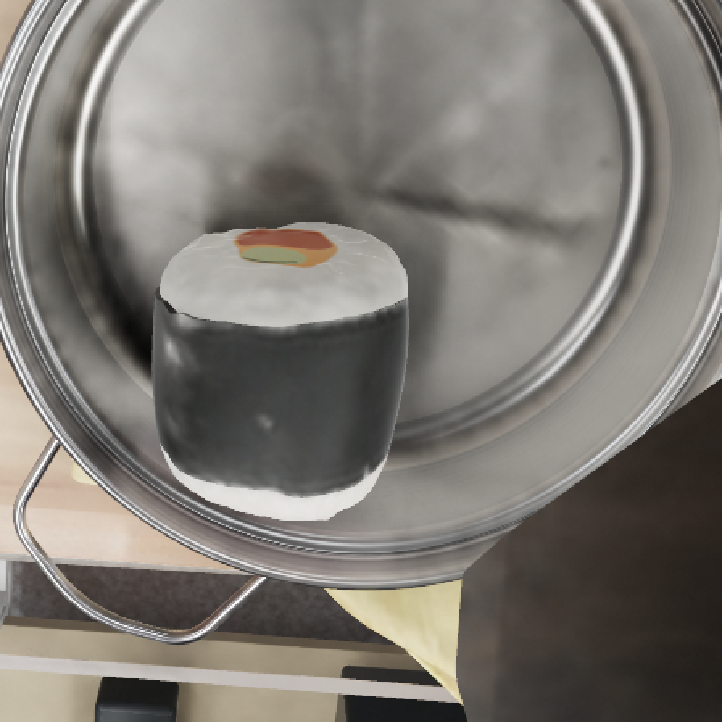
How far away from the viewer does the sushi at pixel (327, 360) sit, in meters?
The camera is 0.131 meters from the sushi at pixel (327, 360).
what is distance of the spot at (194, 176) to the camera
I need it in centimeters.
It's 15.1 centimeters away.
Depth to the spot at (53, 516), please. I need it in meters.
I'd estimate 0.181 meters.
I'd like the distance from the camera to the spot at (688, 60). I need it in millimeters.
Roughly 134 millimeters.
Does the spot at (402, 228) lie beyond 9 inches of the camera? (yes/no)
no
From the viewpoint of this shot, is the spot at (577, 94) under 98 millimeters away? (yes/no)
no
